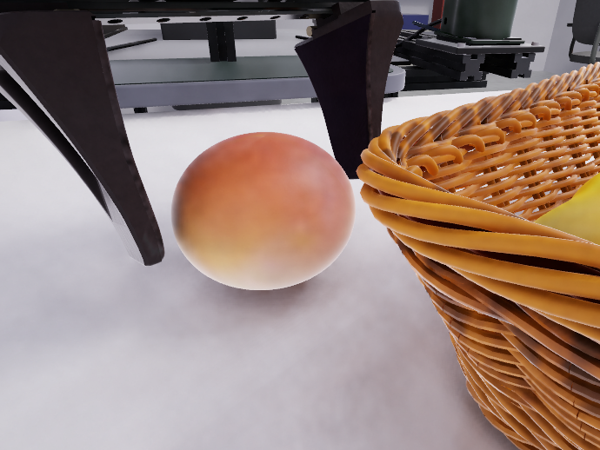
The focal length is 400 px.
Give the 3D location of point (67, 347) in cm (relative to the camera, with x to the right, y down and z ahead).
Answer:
(-7.4, 3.9, 14.0)

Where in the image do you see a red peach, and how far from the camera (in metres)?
(253, 222), 0.124 metres

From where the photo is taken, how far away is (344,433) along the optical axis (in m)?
0.109

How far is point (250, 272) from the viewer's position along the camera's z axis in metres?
0.132

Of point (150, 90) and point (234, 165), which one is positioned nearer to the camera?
point (234, 165)

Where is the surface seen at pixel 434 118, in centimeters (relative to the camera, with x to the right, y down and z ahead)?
(3.8, -3.0, 10.9)

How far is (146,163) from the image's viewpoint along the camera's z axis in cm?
28.0

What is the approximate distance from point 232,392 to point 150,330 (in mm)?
41

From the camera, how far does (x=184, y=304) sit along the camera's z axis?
0.155 meters

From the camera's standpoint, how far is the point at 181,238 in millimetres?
138

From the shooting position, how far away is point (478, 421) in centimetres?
10.8

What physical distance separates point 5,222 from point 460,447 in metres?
0.224

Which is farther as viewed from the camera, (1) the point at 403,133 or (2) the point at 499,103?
(2) the point at 499,103

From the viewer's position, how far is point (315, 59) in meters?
0.185

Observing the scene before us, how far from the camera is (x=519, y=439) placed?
9.6 cm

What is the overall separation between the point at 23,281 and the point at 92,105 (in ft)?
0.325

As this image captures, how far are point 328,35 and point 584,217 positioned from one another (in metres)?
0.126

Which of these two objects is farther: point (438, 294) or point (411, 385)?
point (411, 385)
